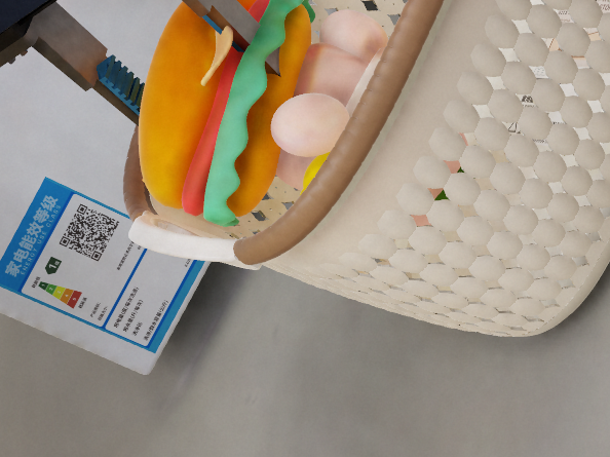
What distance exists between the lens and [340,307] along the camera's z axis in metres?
1.022

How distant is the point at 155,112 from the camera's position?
0.832m

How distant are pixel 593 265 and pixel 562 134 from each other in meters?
0.065

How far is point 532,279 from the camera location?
80.4cm

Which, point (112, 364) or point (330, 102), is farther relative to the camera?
point (112, 364)

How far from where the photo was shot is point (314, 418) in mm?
996

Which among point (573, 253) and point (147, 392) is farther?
point (147, 392)

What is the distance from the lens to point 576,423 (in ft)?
2.648

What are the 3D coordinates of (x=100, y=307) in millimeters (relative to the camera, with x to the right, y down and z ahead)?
(-116, 45, 1097)

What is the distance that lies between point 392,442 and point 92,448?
13.61 inches

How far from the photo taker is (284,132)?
2.716 feet

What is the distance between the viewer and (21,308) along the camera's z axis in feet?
3.544

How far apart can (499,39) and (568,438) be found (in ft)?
0.560

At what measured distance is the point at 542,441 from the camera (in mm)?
822

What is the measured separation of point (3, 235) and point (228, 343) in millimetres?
146

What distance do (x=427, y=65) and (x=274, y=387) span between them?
337mm

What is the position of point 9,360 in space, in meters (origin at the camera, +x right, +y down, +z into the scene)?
(-0.214, 0.096, 1.412)

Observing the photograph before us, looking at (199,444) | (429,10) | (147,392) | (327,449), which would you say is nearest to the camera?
(429,10)

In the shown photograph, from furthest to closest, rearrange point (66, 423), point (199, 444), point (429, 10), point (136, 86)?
point (66, 423) → point (199, 444) → point (136, 86) → point (429, 10)

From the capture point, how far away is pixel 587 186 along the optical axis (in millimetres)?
799

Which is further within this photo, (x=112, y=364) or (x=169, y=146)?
(x=112, y=364)

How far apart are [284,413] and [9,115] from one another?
8.59 inches

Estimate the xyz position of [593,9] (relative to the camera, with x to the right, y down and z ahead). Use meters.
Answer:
(0.117, -0.089, 0.784)
